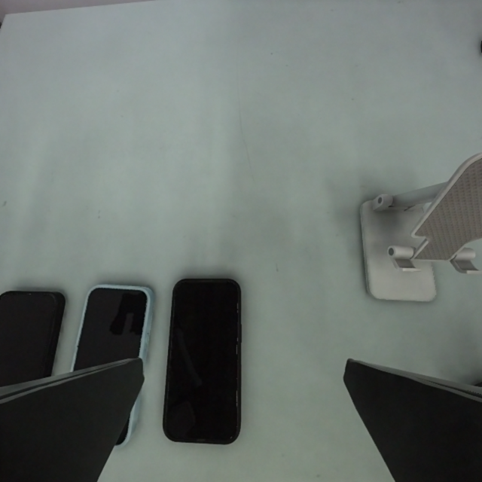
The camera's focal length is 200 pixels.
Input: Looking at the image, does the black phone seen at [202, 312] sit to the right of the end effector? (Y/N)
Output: N
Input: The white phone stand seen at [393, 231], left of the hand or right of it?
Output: Right
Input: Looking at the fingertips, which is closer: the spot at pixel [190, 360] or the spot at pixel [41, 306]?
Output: The spot at pixel [190, 360]
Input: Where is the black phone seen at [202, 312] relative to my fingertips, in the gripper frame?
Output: Left 4.2 cm, down 6.9 cm, forward 11.5 cm
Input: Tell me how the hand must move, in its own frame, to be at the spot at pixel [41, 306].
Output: Left 22.7 cm, down 7.2 cm, forward 12.8 cm
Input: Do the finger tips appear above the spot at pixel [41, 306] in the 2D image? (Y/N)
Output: N
